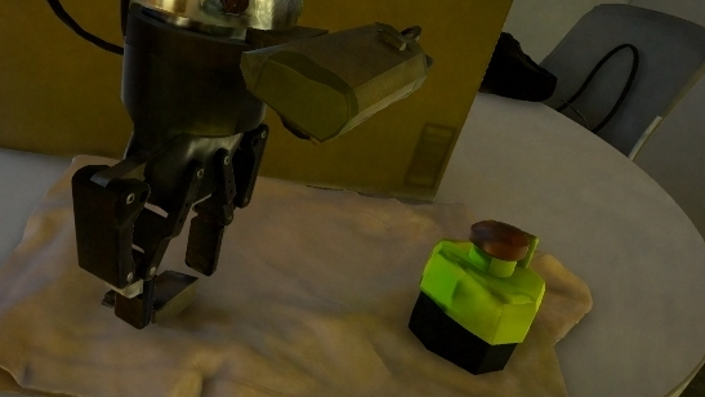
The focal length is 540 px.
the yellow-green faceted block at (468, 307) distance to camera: 359 millimetres
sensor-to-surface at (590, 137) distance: 1080 millimetres
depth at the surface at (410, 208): 563 millimetres
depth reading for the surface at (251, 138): 333 millimetres
